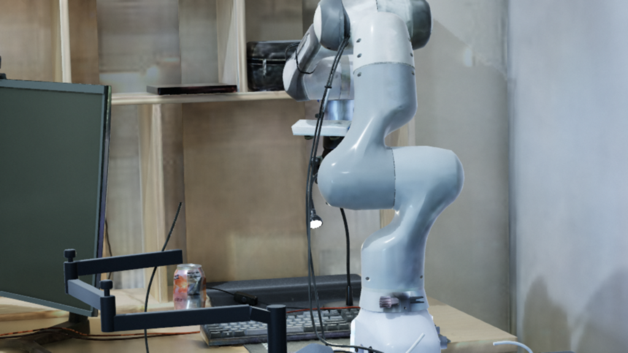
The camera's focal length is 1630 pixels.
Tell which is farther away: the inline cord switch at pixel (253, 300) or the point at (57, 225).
the inline cord switch at pixel (253, 300)
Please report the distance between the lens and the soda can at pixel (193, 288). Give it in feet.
11.6 feet
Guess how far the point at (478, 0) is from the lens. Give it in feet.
13.5 feet
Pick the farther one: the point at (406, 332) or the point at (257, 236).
the point at (257, 236)
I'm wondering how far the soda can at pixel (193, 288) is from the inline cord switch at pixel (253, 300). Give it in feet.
0.7 feet
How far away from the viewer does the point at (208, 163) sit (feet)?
12.9 feet
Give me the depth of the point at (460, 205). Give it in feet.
13.6 feet
